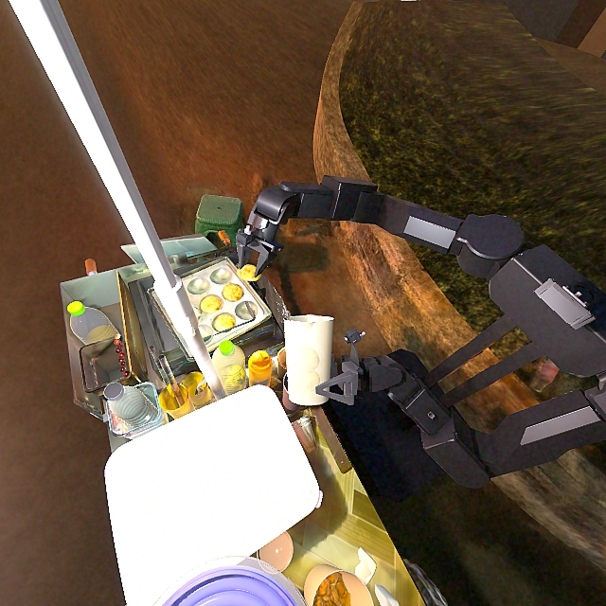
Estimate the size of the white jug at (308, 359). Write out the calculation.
Physical size ≈ 20.0 cm
Edges: (308, 314), (308, 405)
Size in the image = 405 − 314 = 91 px
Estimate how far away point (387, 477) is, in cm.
138.0
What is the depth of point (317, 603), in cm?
58.4
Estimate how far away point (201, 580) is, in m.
0.447
